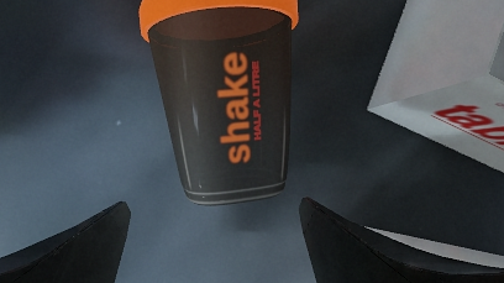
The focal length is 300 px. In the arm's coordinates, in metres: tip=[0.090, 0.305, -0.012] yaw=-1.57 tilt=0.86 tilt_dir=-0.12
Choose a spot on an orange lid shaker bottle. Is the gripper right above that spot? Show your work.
Orange lid shaker bottle: pixel (226, 146)
Where the gripper would land: (211, 195)
Offset right in the image ≈ 0.007 m
Offset up in the image ≈ 0.024 m
Image right, in the arm's axes = (cos(yaw), sin(yaw)) = (cos(-1.57), sin(-1.57)) = (0.001, -1.000)
Image up, in the arm's axes = (-sin(yaw), cos(yaw)) = (1.000, 0.001)
Move = offset right · image right + offset up · image up = 0.007 · (0.001, -1.000) + 0.024 · (1.000, 0.001) = (0.024, -0.007) m
Goal = tip + move = (0.090, 0.305) + (0.024, -0.007) = (0.114, 0.298) m
Distance to move = √(0.024² + (-0.007)²) = 0.025 m
Lined up (within 0.02 m)? 0.025 ≥ 0.02, so no
